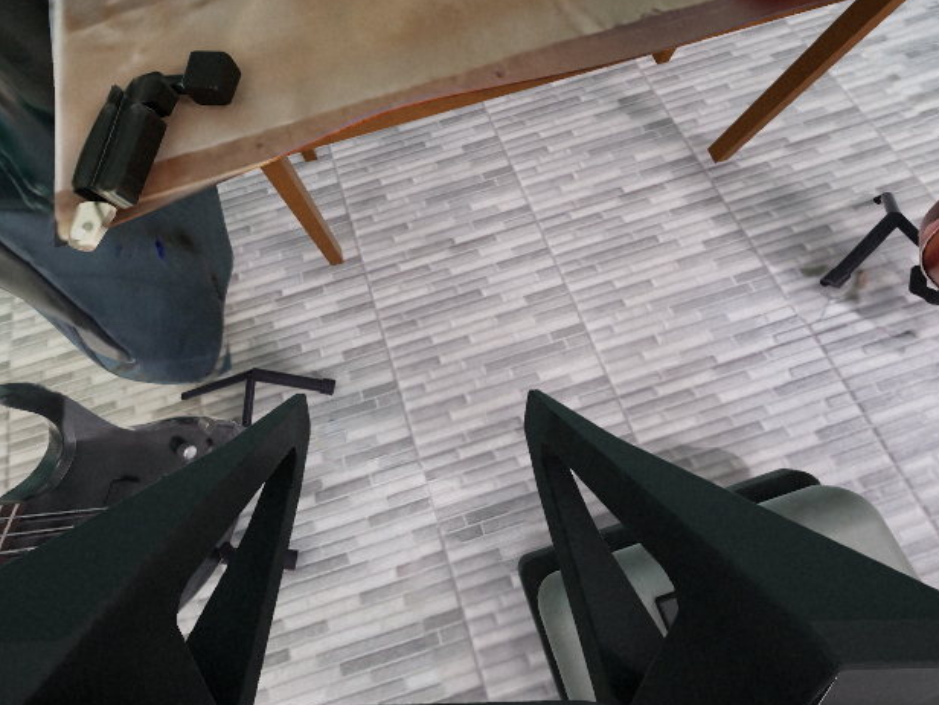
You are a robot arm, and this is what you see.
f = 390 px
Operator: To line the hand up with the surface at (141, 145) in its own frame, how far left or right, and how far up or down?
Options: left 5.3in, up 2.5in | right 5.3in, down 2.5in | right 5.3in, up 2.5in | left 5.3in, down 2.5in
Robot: left 5.3in, up 2.5in
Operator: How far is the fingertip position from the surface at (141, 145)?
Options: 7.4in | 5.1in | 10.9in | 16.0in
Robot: 7.4in
